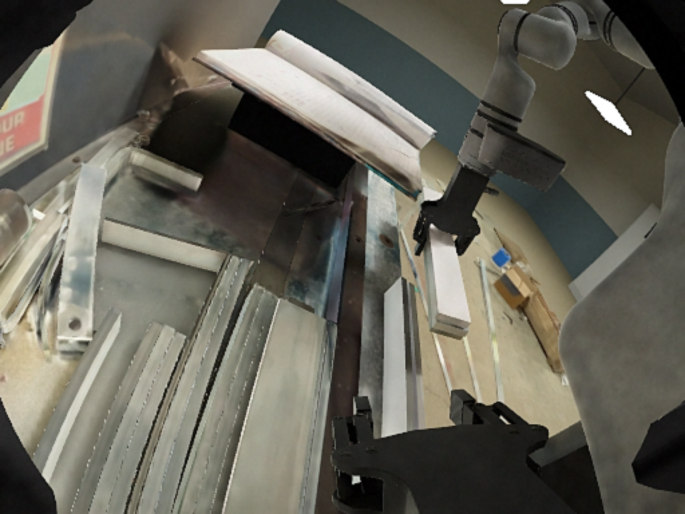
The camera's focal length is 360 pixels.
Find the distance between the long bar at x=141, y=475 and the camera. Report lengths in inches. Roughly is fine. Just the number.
6

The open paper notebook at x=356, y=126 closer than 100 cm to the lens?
yes

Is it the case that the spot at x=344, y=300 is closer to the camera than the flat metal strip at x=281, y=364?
no

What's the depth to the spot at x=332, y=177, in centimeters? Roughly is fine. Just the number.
62

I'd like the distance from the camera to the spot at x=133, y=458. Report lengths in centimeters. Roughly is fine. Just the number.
17

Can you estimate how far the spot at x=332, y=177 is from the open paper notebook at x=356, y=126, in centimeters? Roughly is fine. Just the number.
17

